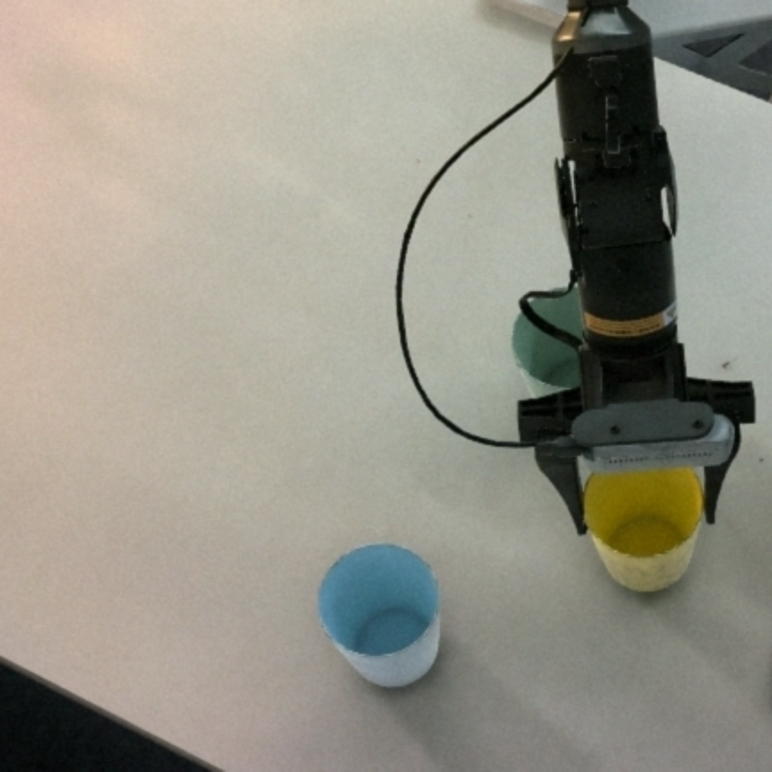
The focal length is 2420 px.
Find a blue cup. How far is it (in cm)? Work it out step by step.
Position in the image: (394, 622)
Edges: (377, 543), (377, 684)
Span in pixels = 684 - 543 = 141 px
True span: about 9.3 cm
Distance from the camera = focal length * true span / span in pixels = 2420 * 9.3 / 141 = 159.6 cm
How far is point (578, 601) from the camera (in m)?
1.559
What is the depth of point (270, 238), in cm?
170.0
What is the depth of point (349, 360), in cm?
165.2
